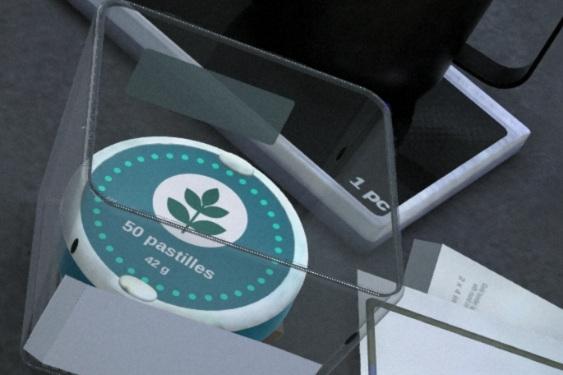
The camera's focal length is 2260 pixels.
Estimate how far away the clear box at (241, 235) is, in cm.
69.5
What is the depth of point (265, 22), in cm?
81.9
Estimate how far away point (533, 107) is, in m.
0.914
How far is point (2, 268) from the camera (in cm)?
70.3
